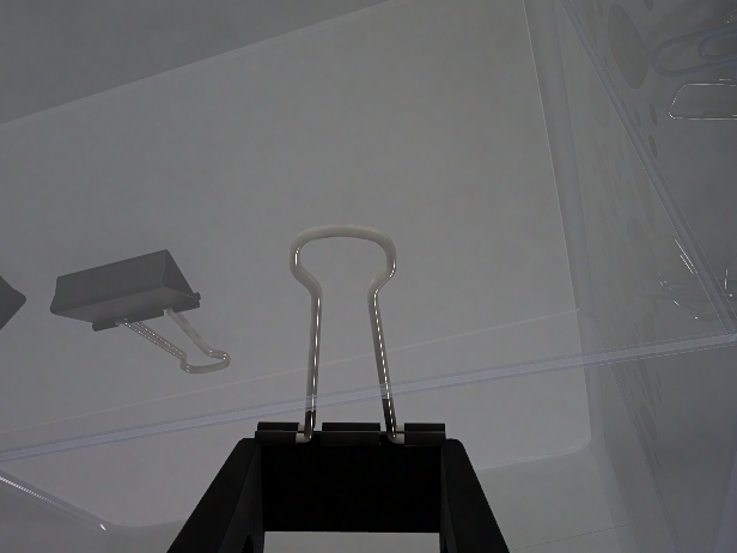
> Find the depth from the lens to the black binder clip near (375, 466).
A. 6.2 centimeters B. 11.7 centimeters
B
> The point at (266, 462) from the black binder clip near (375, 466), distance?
1.9 centimeters.
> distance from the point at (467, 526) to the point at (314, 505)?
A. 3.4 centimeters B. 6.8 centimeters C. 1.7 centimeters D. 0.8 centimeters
A
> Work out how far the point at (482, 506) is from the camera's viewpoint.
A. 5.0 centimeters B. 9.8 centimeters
B
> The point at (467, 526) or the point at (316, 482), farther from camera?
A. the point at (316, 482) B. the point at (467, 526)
A
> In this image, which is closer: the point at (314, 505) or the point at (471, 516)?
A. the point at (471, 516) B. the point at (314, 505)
A
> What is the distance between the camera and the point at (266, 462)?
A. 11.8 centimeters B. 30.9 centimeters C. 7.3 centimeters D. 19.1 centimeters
A
